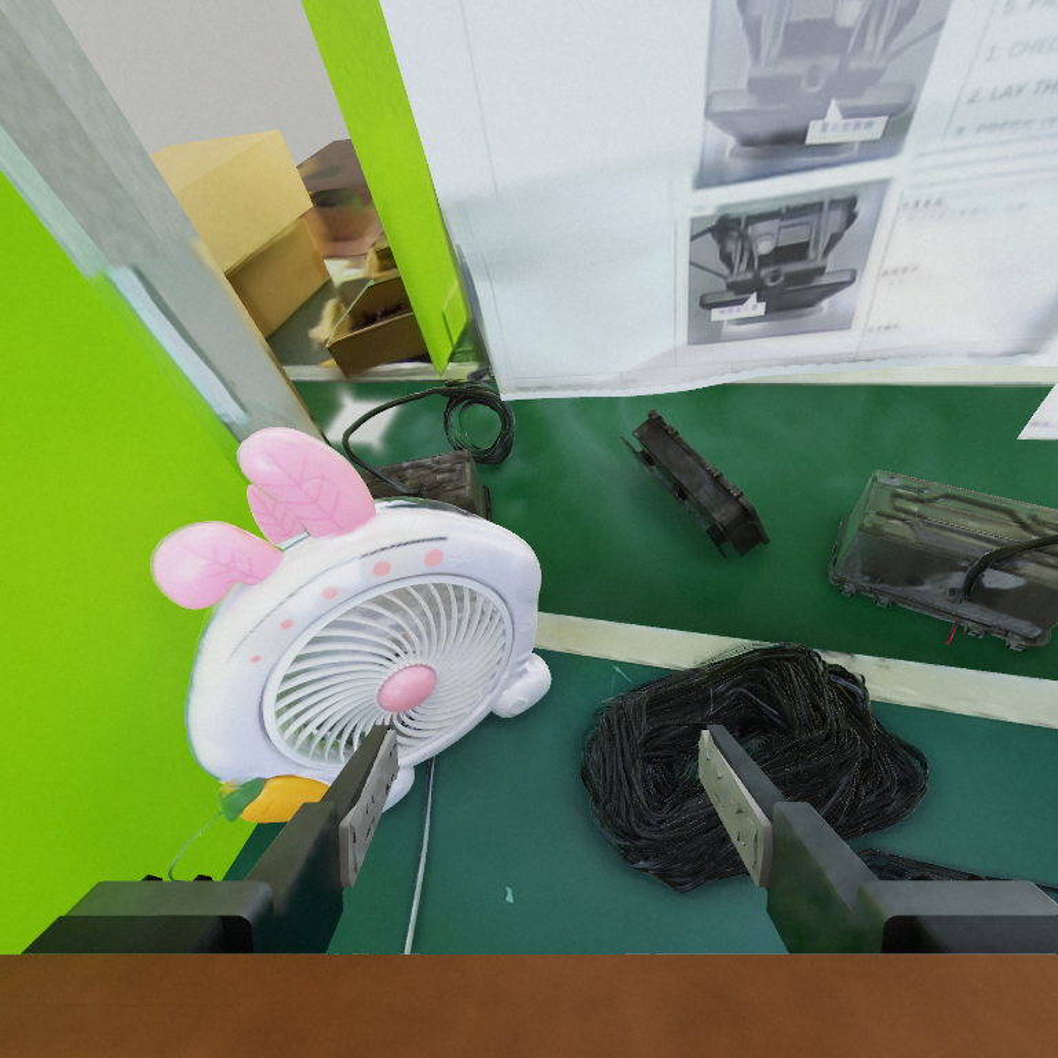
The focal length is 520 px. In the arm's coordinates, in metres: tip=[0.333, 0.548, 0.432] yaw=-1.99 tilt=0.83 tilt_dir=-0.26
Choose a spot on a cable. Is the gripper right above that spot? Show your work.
Cable: pixel (411, 929)
Spot straight below the gripper: (608, 873)
Offset right in the picture ≈ -0.154 m
Offset up in the picture ≈ -0.035 m
Picture right, in the arm's axes = (cos(yaw), sin(yaw)) = (cos(-1.99), sin(-1.99)) = (-0.407, -0.913)
Picture up, in the arm's axes = (-sin(yaw), cos(yaw)) = (0.913, -0.407)
Move = offset right * picture right + offset up * picture up = -0.154 * (-0.407, -0.913) + (-0.035) * (0.913, -0.407) = (0.031, 0.155) m
Goal = tip + move = (0.333, 0.548) + (0.031, 0.155) = (0.364, 0.703) m
Distance to move = sqrt(0.031^2 + 0.155^2) = 0.158 m
Lined up (within 0.02 m)? 0.158 >= 0.02, so no
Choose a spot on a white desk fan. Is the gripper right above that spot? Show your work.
White desk fan: pixel (460, 588)
Spot straight below the gripper: (608, 873)
Offset right in the picture ≈ -0.092 m
Offset up in the picture ≈ 0.175 m
Picture right, in the arm's axes = (cos(yaw), sin(yaw)) = (cos(-1.99), sin(-1.99)) = (-0.407, -0.913)
Picture up, in the arm's axes = (-sin(yaw), cos(yaw)) = (0.913, -0.407)
Move = offset right * picture right + offset up * picture up = -0.092 * (-0.407, -0.913) + 0.175 * (0.913, -0.407) = (0.197, 0.013) m
Goal = tip + move = (0.333, 0.548) + (0.197, 0.013) = (0.530, 0.561) m
Distance to move = sqrt(0.197^2 + 0.013^2) = 0.197 m
Lined up (within 0.02 m)? 0.197 >= 0.02, so no
